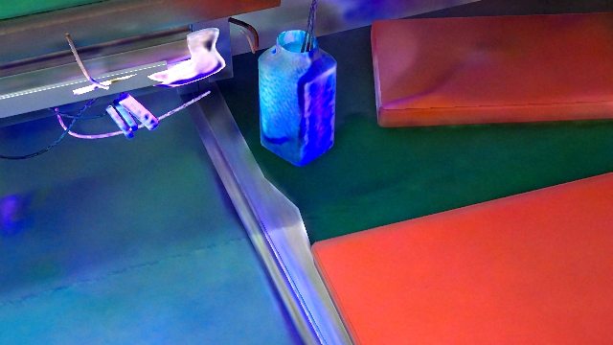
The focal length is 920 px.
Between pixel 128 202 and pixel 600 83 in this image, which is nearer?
pixel 128 202

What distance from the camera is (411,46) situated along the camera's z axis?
1033 millimetres

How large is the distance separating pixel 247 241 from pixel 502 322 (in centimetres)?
24.3

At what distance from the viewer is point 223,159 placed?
3.047 ft

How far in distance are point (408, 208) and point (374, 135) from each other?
112mm

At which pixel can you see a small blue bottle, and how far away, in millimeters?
[289, 74], 858 millimeters

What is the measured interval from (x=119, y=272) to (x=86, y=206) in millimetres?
95

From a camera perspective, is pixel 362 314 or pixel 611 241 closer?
pixel 362 314

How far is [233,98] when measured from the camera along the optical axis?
100.2 cm

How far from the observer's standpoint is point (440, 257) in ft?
2.59

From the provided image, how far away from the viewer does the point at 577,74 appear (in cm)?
99.1

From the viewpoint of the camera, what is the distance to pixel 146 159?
3.044 ft

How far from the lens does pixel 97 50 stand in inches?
25.02

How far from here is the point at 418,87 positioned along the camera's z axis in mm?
975

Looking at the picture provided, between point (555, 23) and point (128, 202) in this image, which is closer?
point (128, 202)

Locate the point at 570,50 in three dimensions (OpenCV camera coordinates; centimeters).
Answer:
(29.5, -13.7, 102.5)

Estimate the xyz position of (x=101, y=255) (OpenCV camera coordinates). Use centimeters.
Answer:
(-18.6, 7.5, 83.1)

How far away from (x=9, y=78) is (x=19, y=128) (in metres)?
0.37
